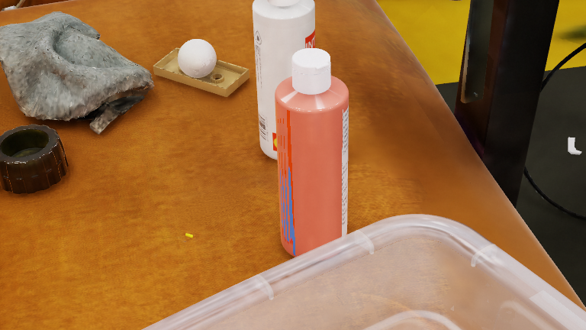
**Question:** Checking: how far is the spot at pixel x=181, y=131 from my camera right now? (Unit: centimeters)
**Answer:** 86.0 centimetres

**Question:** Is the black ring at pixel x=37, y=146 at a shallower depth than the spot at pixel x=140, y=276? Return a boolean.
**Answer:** False

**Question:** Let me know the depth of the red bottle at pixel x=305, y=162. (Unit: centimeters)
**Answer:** 65.6 centimetres

